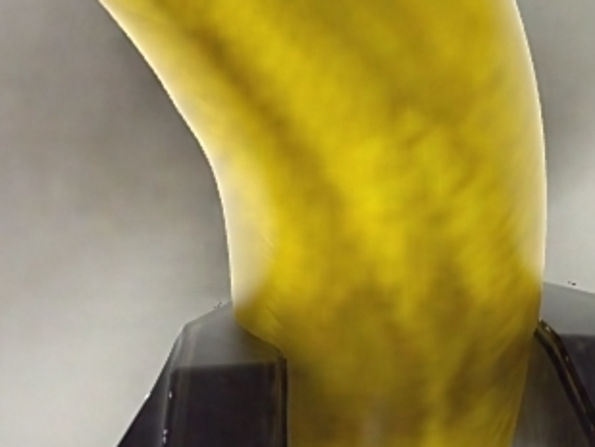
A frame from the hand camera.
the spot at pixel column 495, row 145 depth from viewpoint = 5.5 centimetres
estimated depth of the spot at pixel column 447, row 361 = 6.9 centimetres
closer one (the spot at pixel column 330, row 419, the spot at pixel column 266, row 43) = the spot at pixel column 266, row 43
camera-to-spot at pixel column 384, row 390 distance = 7.2 centimetres
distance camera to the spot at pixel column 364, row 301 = 6.3 centimetres
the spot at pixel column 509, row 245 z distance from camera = 6.3 centimetres
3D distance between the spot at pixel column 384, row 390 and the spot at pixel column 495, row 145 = 2.3 centimetres
